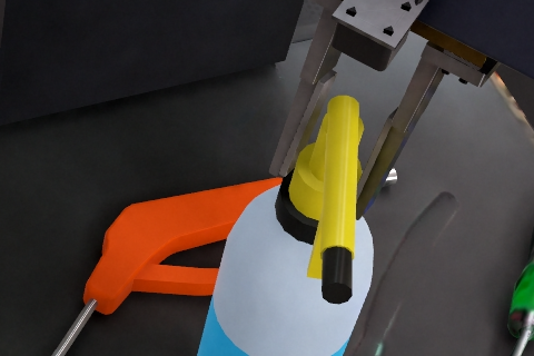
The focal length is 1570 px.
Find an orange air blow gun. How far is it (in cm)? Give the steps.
Position in the image: (124, 257)
Endpoints: (140, 202), (178, 294)
Apparent size = √((178 − 140)² + (294 − 202)²) = 100 px
Real size ≈ 6.1 cm
Depth = focal length × real size / apparent size = 1570 × 6.1 / 100 = 95.8 cm
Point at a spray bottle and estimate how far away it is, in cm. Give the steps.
Position in the image: (264, 289)
Endpoints: (239, 217), (373, 251)
Apparent size = √((373 − 239)² + (251 − 217)²) = 138 px
Real size ≈ 6.4 cm
Depth = focal length × real size / apparent size = 1570 × 6.4 / 138 = 72.8 cm
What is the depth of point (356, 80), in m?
1.08
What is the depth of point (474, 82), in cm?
62.7
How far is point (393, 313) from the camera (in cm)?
96.7
